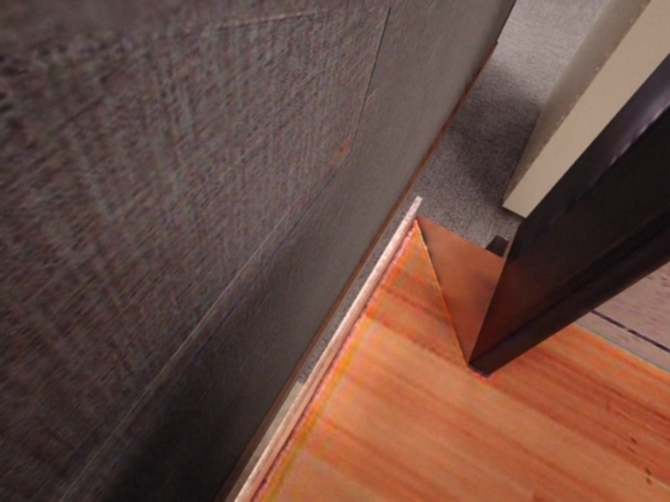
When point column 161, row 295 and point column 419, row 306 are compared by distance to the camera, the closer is point column 161, row 295.
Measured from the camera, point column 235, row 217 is 20 cm away.
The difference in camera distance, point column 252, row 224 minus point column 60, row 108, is 14 cm.
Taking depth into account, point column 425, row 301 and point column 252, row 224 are 9 cm apart.
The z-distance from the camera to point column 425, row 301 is 22 cm.
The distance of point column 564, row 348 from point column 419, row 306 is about 7 cm.
